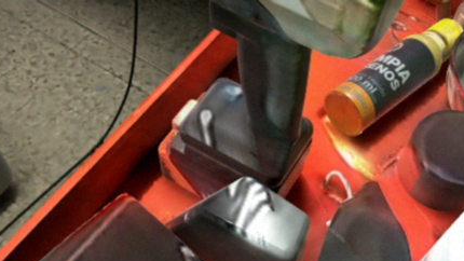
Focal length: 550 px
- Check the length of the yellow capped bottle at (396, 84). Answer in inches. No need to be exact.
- 5 in or so.
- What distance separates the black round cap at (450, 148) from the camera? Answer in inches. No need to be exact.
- The camera is 17 in from the black round cap at (450, 148).
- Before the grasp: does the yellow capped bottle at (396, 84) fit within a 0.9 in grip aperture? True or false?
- False.
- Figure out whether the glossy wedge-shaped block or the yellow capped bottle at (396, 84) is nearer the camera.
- Looks like the glossy wedge-shaped block.
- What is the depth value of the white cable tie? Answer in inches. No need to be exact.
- About 18 in.
